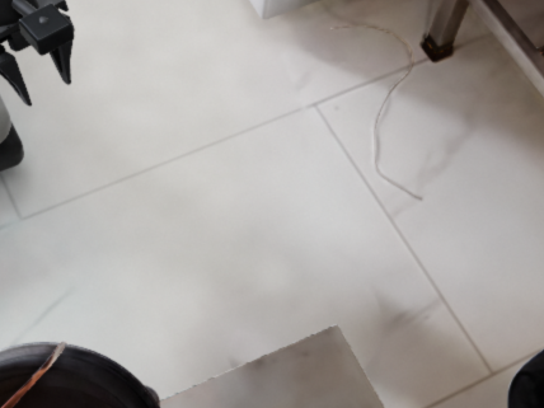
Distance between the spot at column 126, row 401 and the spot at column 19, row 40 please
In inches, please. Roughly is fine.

16 inches

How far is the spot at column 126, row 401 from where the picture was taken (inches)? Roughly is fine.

34 inches

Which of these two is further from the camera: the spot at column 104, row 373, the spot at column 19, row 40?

the spot at column 19, row 40

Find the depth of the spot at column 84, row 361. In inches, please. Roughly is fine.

34 inches

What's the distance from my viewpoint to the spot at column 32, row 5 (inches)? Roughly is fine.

41 inches

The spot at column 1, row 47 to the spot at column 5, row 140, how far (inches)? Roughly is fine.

26 inches

